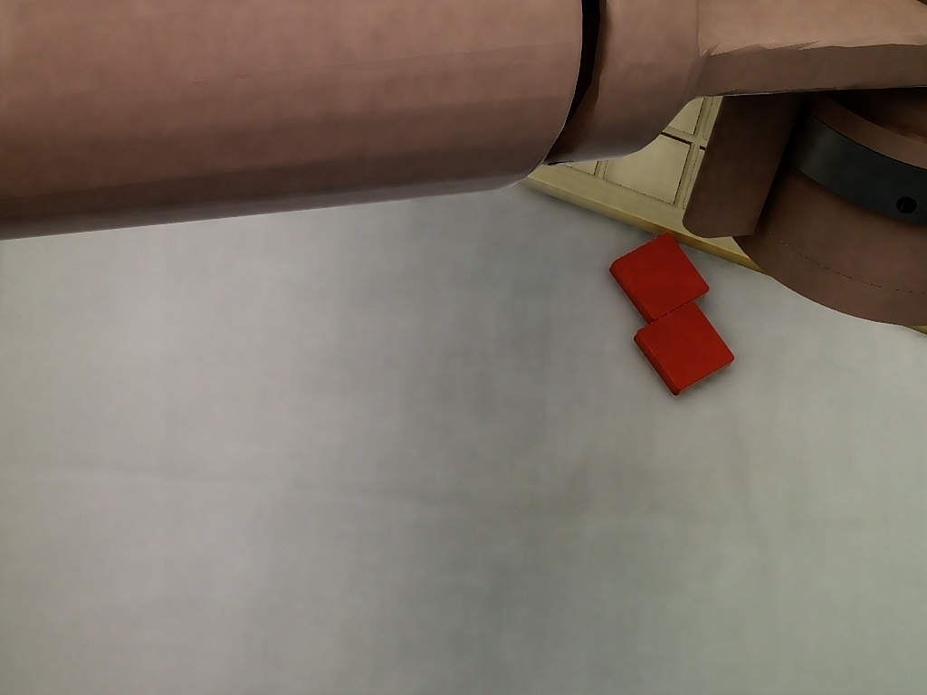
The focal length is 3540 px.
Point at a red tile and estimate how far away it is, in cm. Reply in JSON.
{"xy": [673, 278], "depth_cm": 120.8}
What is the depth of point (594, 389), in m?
1.188
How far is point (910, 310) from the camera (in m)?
0.765
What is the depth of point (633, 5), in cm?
66.8
